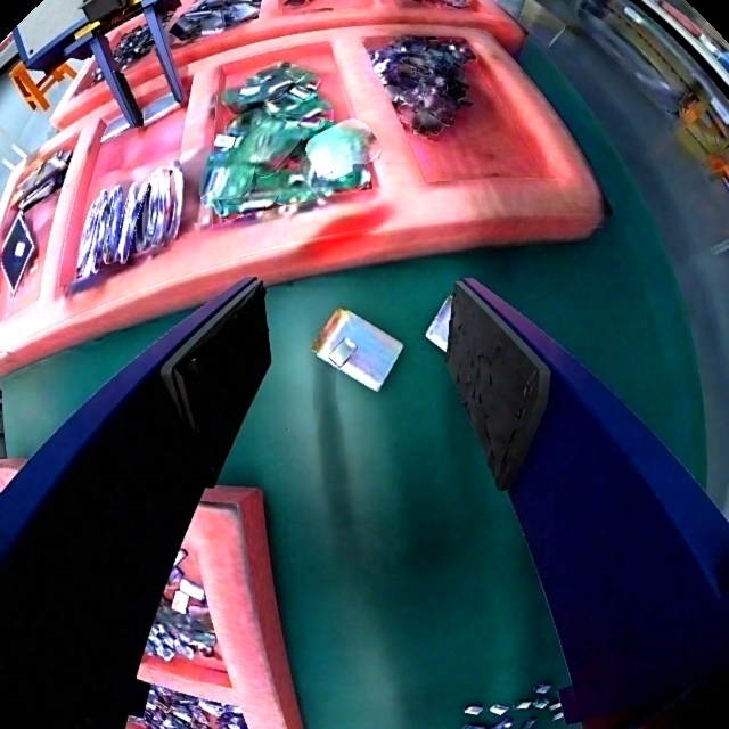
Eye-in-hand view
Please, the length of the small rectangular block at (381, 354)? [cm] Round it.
I make the small rectangular block at (381, 354) about 4 centimeters.
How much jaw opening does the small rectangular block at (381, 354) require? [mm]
I'd estimate 28 millimeters.
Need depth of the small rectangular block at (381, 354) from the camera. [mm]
166 millimeters from the camera.
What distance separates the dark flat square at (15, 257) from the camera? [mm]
Approximately 153 millimeters.
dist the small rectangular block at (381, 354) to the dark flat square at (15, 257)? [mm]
Roughly 300 millimeters in a straight line.
